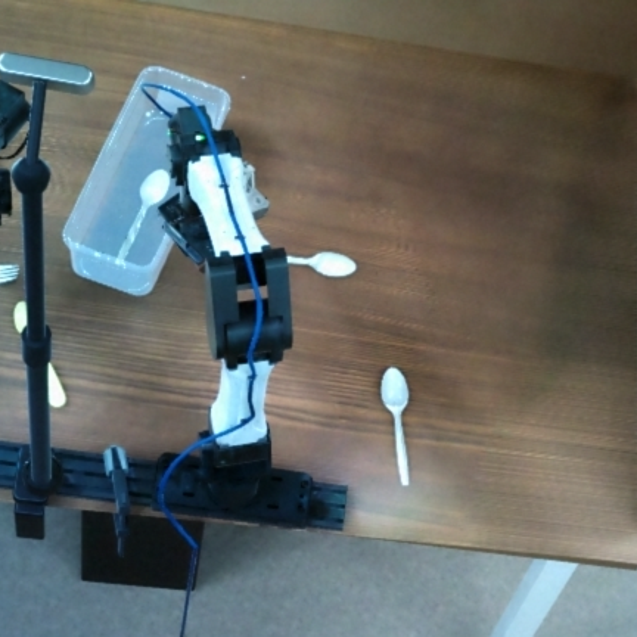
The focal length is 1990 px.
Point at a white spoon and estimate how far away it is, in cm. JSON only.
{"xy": [329, 269], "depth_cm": 279.5}
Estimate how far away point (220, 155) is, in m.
2.38
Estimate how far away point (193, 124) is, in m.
2.47
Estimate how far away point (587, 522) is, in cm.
269.8
